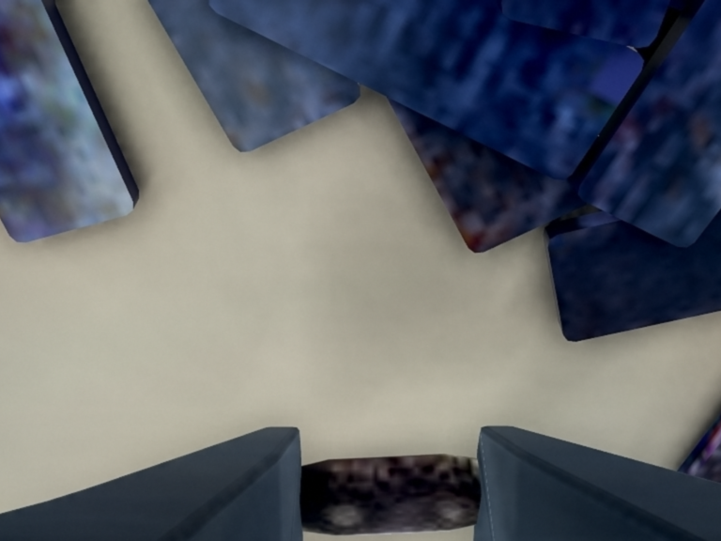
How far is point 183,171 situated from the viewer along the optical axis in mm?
68

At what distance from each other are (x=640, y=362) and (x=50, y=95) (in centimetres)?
5.2

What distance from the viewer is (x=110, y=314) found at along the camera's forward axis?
0.074 m

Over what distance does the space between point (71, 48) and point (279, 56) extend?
0.048 feet

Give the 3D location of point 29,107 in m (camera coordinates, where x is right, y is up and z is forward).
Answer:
(-0.023, 0.012, 0.063)

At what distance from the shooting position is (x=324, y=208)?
6.9 centimetres

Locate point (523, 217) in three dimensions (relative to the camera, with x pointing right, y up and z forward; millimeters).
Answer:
(12, 4, 67)

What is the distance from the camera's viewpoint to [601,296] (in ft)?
0.232

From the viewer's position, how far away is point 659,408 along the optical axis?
3.11 inches

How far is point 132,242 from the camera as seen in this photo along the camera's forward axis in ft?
0.232

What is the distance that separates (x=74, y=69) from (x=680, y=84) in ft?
0.136

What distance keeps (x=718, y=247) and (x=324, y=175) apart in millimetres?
31

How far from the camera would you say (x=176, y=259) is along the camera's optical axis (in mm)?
72

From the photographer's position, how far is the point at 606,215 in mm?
68
